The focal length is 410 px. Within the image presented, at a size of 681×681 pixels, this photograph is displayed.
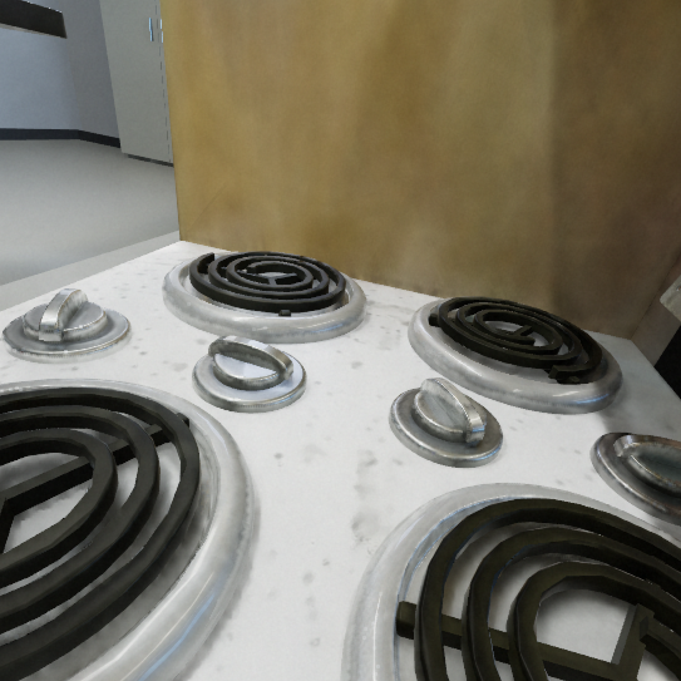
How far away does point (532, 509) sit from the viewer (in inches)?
4.86

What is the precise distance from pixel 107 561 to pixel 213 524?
0.086 ft

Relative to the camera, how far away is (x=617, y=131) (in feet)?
0.91

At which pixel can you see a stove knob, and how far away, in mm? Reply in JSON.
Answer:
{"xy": [73, 324], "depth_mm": 204}

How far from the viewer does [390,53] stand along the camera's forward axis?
292mm

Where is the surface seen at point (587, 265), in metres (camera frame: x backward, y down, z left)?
(-0.309, -0.052, -0.185)

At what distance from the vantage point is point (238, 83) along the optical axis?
1.056ft

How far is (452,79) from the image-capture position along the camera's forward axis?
11.37 inches

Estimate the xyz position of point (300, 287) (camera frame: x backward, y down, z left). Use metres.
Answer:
(-0.273, -0.030, 0.024)

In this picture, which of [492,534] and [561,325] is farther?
[561,325]

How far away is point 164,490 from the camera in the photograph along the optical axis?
0.417 ft

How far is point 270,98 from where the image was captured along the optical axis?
321 mm

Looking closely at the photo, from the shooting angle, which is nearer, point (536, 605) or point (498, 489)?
point (536, 605)

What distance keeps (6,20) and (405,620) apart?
430 millimetres

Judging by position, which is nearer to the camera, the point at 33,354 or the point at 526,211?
the point at 33,354

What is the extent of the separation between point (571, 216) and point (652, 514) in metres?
0.22

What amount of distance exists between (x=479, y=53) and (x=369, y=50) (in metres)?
0.07

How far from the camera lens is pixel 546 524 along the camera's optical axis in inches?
5.18

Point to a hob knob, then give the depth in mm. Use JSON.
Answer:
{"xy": [450, 424], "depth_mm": 170}
